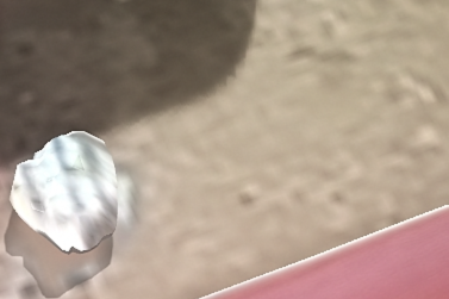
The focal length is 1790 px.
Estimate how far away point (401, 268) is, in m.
1.108
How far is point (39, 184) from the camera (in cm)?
116.3
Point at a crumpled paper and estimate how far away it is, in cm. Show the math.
Pixel: (86, 209)
Edges: (30, 225), (114, 164)
Size in pixels = √((114 − 30)² + (225 − 164)²) = 104 px
Actual size ≈ 7.0 cm
Depth = focal length × actual size / size in pixels = 1790 × 7.0 / 104 = 120.5 cm
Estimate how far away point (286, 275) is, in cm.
112.0
